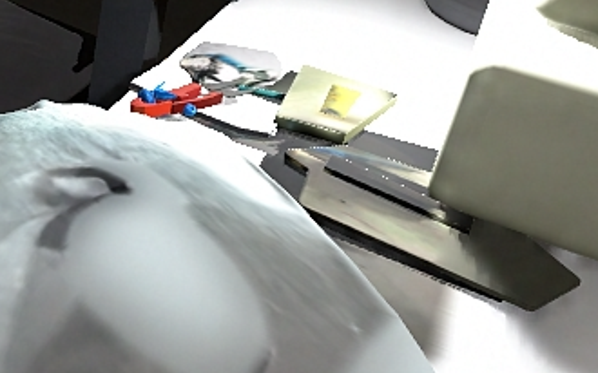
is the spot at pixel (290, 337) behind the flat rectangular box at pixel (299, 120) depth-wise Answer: No.
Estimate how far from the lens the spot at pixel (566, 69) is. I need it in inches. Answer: Approximately 24.3 inches.
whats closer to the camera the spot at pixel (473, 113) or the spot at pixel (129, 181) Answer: The spot at pixel (129, 181).
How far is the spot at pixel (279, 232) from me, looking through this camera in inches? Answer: Approximately 21.2 inches.
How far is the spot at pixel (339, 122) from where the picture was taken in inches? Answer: Approximately 27.9 inches.
